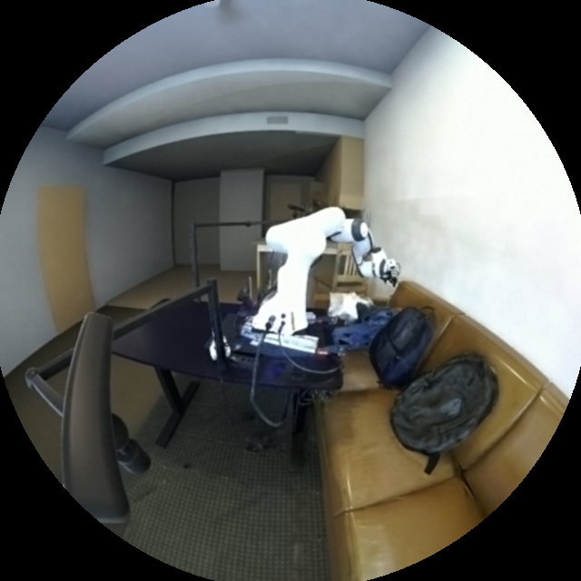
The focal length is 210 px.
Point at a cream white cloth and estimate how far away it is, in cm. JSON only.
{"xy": [343, 304], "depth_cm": 135.7}
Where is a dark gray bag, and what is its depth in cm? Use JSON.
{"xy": [428, 401], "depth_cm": 62.8}
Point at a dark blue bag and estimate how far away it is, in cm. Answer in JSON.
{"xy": [390, 349], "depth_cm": 96.5}
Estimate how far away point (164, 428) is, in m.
0.91
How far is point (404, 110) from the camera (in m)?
1.09
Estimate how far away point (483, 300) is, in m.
0.69
